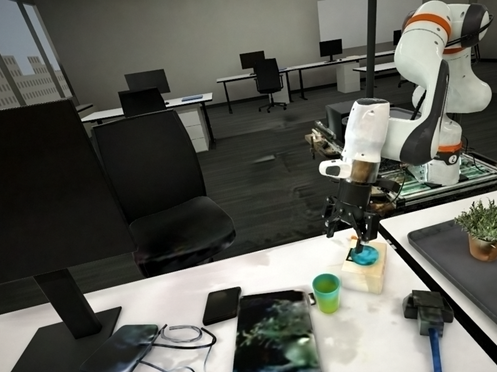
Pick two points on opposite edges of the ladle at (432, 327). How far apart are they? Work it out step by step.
Real size ≈ 8.5 cm
Edge pixels: (420, 334), (454, 316)
Apparent size = √((454 − 420)² + (334 − 316)²) = 38 px
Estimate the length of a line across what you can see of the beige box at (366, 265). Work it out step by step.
Real size ≈ 11.2 cm
Edge pixels: (344, 262), (384, 269)
Apparent size = √((384 − 344)² + (269 − 262)²) = 41 px
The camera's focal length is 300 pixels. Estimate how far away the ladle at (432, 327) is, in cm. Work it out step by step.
Depth = focal length × real size / apparent size = 300 × 8.5 / 38 = 67.1 cm
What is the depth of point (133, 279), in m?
2.085
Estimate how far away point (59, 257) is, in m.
0.602
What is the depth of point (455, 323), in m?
0.650
